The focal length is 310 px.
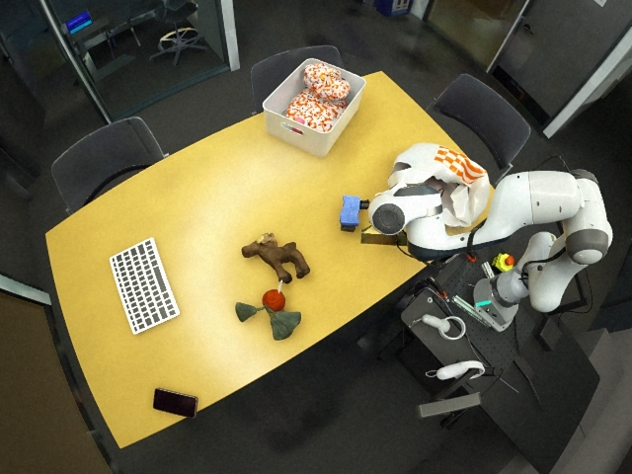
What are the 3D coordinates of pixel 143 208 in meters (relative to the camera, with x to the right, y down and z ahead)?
(-0.661, -0.108, 1.059)

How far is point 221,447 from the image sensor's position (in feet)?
5.201

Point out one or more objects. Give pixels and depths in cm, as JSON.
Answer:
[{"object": "keyboard", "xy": [133, 271], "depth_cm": 95.4}, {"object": "white plastic bin", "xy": [317, 139], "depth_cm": 110.0}, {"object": "chair", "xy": [83, 181], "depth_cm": 107.2}, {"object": "brown plush toy", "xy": [277, 254], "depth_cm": 98.0}]

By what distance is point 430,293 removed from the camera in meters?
1.119

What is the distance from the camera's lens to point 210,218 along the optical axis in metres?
1.068

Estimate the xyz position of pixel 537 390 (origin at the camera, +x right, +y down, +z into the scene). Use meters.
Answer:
(0.957, 0.663, 0.980)

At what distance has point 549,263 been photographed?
0.674 m

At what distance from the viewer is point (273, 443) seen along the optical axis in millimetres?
1628

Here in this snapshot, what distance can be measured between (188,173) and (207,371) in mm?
742

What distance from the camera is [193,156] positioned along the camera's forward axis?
1163 millimetres

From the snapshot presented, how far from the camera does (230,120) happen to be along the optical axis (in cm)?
248.7

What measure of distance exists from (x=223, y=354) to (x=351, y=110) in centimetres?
103.5

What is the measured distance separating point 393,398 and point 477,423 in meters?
0.630

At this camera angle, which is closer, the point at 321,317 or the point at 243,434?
the point at 321,317

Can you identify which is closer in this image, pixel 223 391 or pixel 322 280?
pixel 223 391

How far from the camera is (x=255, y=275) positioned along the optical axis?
3.304 ft

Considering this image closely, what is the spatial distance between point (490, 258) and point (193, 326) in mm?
1210

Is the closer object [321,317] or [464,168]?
[321,317]
